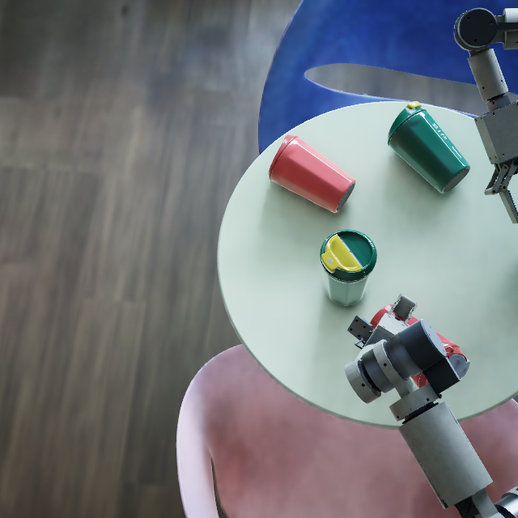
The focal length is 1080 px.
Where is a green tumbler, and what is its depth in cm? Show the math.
Pixel: (423, 149)
Endpoints: (403, 123), (460, 181)
Size in pixels = √((460 − 403)² + (181 − 123)²) = 81 px
True size ≈ 13.7 cm
Distance from the camera = focal length × true size ÷ size in pixels = 1080 × 13.7 ÷ 81 = 182.7 cm
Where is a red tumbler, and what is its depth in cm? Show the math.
Pixel: (319, 171)
Endpoints: (280, 156), (351, 194)
Size in pixels = √((351 − 280)² + (194 − 156)²) = 81 px
True size ≈ 13.7 cm
Distance from the camera = focal length × true size ÷ size in pixels = 1080 × 13.7 ÷ 81 = 182.7 cm
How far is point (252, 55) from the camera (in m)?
2.816
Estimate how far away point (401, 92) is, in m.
2.751
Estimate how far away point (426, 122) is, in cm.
181.9
